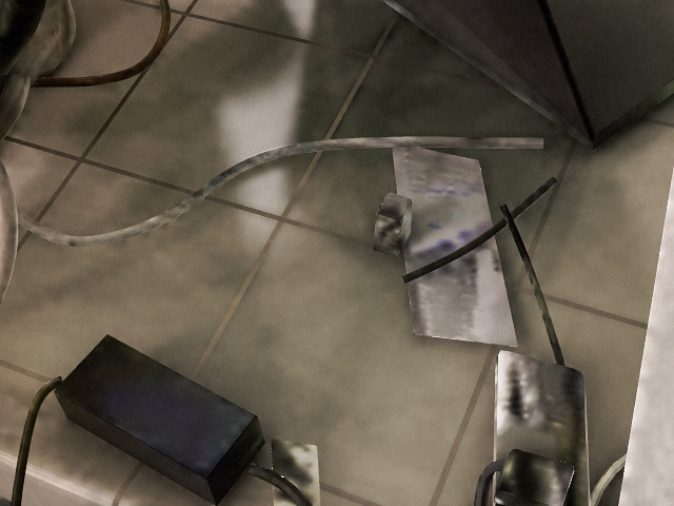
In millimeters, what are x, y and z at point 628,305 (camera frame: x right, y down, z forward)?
(164, 29, 652)

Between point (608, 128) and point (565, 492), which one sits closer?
point (565, 492)

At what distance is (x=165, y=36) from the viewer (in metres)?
0.836

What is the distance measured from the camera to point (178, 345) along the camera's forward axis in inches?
26.32

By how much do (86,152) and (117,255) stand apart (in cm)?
9.8

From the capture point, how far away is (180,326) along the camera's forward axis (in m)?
0.677

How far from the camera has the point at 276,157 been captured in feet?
2.457

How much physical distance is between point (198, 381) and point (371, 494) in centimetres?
12.3

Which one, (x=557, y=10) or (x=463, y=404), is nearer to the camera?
(x=463, y=404)

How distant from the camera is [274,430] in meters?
0.626

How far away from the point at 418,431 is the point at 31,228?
0.286 meters

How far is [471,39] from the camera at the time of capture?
743 millimetres

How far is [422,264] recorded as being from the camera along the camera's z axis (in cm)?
68.1

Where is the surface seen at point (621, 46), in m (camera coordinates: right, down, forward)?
(0.187, -0.135, 0.763)

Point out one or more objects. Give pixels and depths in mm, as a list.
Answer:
- black power adapter (107,377): 622 mm

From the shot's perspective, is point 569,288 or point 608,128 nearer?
point 569,288

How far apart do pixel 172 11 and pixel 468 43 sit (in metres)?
0.237

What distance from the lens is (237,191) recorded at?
0.740 metres
